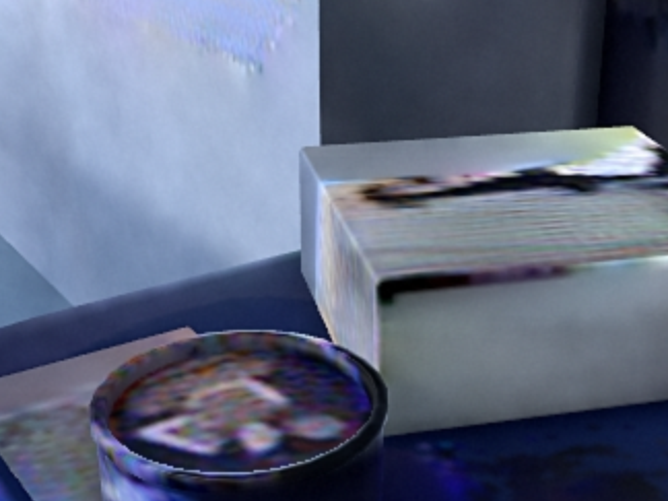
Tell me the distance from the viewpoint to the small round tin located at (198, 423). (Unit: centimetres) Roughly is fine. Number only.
28
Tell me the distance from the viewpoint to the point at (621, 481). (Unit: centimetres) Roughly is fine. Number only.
30
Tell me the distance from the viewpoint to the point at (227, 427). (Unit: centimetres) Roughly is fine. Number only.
27
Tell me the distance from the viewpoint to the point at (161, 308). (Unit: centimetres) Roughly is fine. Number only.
40
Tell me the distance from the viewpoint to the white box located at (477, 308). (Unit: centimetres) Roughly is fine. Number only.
31
